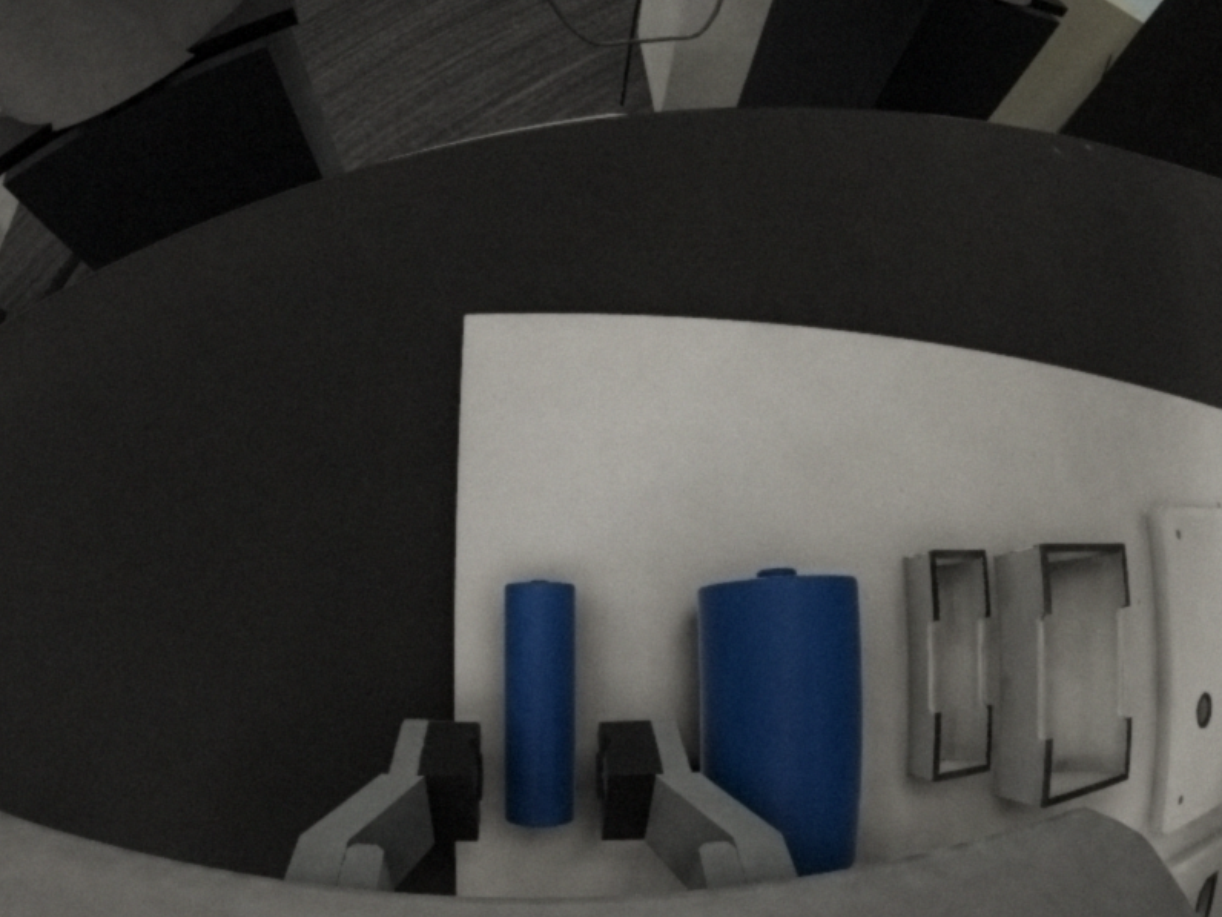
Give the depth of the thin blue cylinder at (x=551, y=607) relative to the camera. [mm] 123 mm from the camera.
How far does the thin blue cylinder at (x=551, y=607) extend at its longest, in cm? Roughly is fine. I'd put the thin blue cylinder at (x=551, y=607) at 5 cm.
